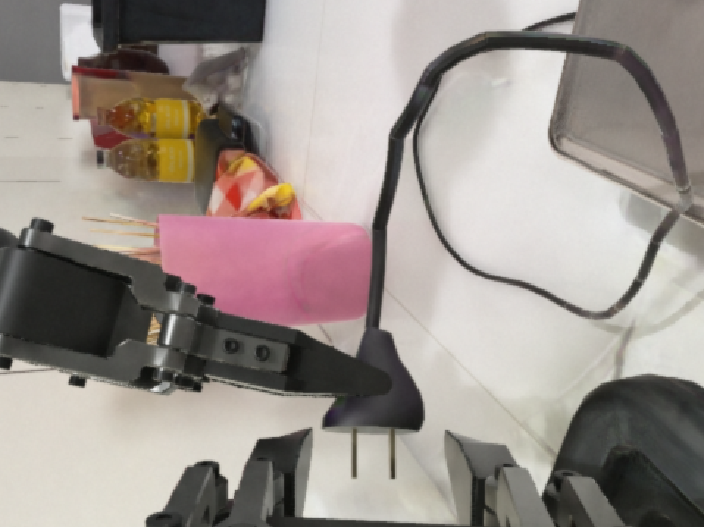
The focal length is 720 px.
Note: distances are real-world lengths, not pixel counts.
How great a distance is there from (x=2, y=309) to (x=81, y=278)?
0.023 m

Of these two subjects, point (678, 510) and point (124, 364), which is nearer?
point (124, 364)

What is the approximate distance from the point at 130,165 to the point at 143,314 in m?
1.173

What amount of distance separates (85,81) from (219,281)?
98.1cm

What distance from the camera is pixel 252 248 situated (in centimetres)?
73.6

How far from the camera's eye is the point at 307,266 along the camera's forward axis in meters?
0.756

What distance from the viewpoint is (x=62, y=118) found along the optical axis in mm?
1953

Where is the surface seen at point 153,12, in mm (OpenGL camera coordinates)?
(-301, 380, -1085)

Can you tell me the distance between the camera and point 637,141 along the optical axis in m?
0.316

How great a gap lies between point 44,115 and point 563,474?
81.15 inches

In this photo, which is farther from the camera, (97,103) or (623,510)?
(97,103)

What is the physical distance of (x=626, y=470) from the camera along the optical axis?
10.56 inches

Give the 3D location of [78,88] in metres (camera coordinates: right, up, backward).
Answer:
(-0.573, 0.366, -1.489)

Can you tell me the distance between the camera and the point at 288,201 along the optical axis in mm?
1055

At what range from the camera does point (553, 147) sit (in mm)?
361

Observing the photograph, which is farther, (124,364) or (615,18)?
(615,18)

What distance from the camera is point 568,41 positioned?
198mm
